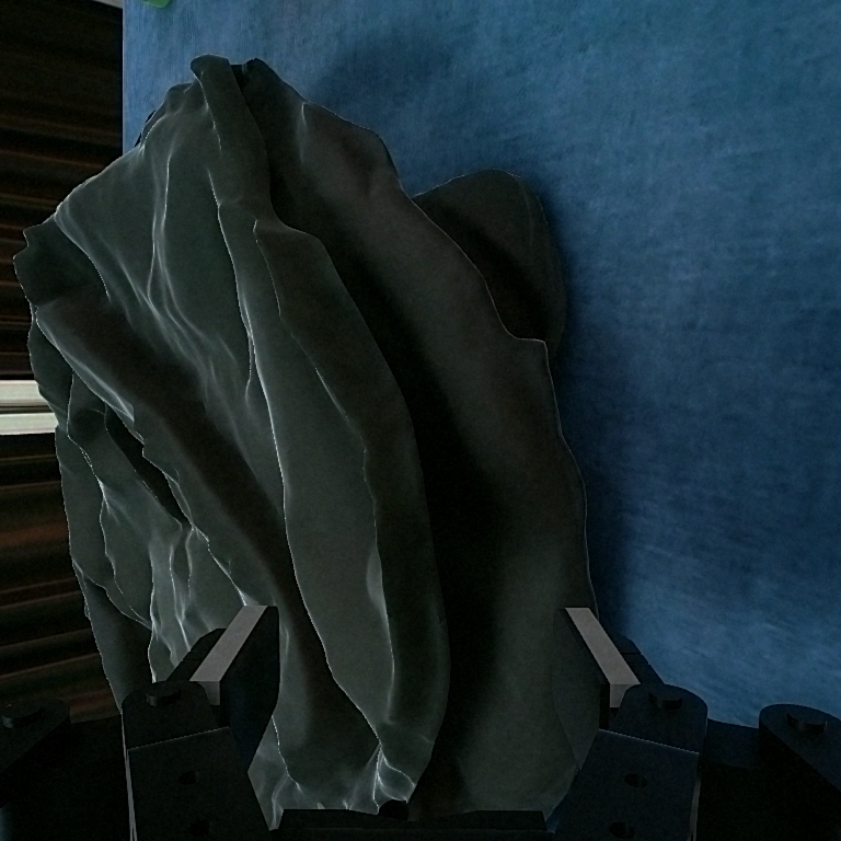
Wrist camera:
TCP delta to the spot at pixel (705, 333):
2.7 inches to the right, 2.7 inches up and 0.9 inches forward
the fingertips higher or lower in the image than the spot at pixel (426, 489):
lower
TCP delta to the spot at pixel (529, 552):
1.1 inches to the right, 0.6 inches up and 1.0 inches forward
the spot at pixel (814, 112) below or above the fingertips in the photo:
above
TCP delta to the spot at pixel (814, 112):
3.2 inches to the right, 4.5 inches up and 0.2 inches forward
